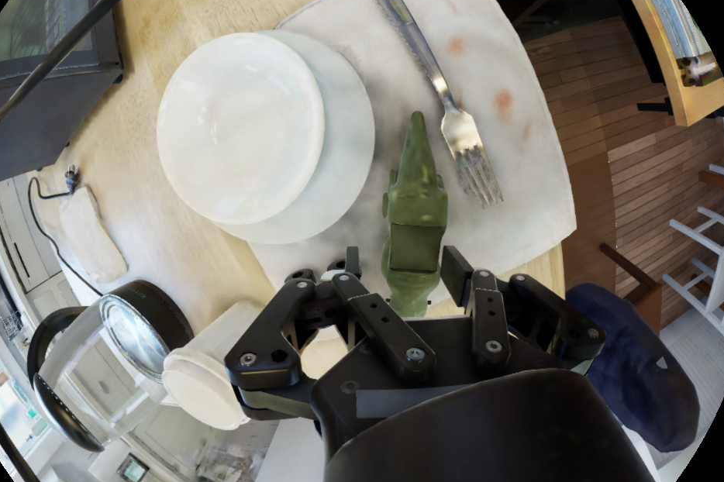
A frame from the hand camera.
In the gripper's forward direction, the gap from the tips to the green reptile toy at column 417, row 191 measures 0.3 in.
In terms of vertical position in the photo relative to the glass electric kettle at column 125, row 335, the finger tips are further up.
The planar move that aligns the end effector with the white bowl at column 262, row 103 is 3.9 in left and 4.0 in up.
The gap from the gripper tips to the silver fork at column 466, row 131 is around 4.2 in.
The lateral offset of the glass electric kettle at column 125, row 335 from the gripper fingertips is 10.6 in left.
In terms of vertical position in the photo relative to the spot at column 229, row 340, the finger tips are further up.
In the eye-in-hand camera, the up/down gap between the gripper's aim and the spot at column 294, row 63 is 4.8 in up.
